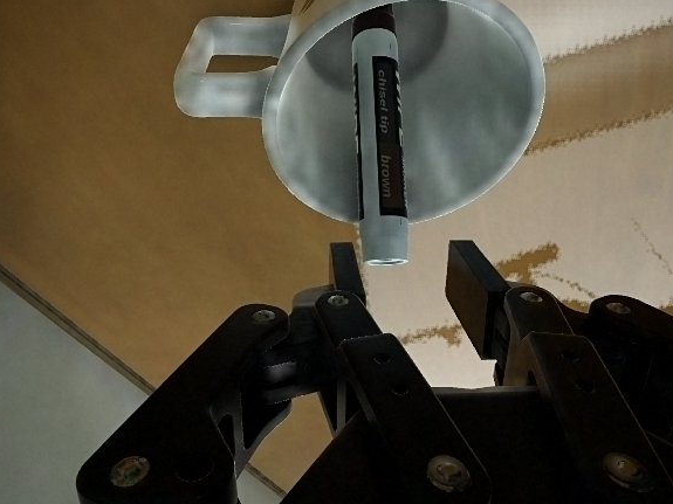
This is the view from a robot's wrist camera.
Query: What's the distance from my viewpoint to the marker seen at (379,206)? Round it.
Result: 19 cm
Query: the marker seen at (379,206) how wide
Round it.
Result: 2 cm
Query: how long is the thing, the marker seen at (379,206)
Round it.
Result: 9 cm
